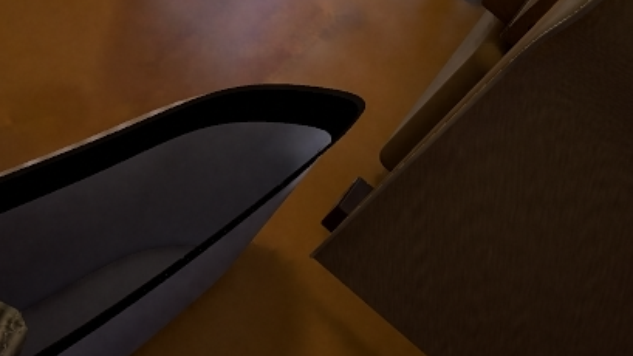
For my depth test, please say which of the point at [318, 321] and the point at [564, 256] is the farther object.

the point at [318, 321]

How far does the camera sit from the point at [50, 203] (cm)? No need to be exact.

62 cm

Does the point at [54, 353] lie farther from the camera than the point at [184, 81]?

no

